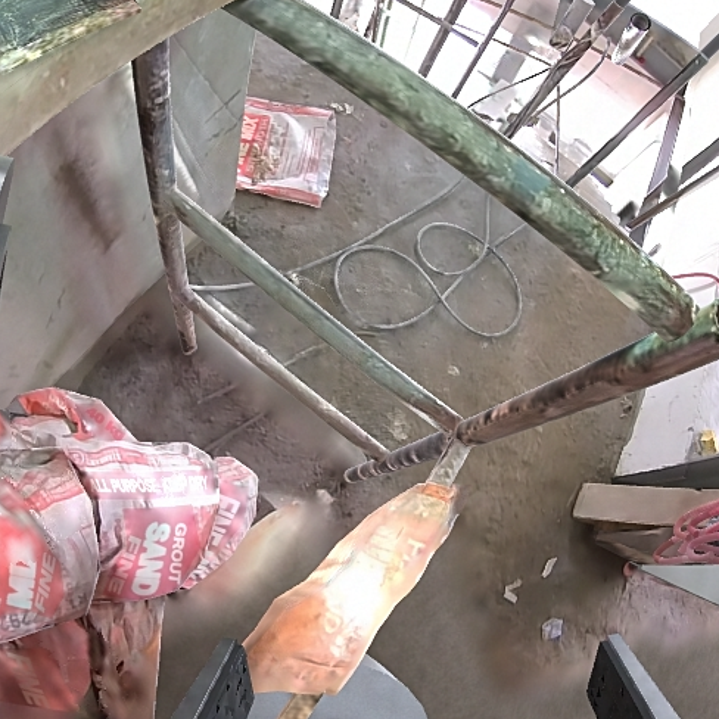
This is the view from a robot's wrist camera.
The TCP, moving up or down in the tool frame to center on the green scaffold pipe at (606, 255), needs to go 0.136 m up.
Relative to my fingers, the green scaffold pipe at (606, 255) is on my right.
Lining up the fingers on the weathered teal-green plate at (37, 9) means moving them 0.210 m left and 0.271 m up.
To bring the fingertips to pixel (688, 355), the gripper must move 0.209 m right, 0.064 m up and 0.228 m forward.
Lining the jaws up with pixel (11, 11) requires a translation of 0.228 m left and 0.273 m up.
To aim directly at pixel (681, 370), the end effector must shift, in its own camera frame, up.
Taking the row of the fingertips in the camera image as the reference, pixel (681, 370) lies above it.
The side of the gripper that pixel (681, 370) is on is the right.
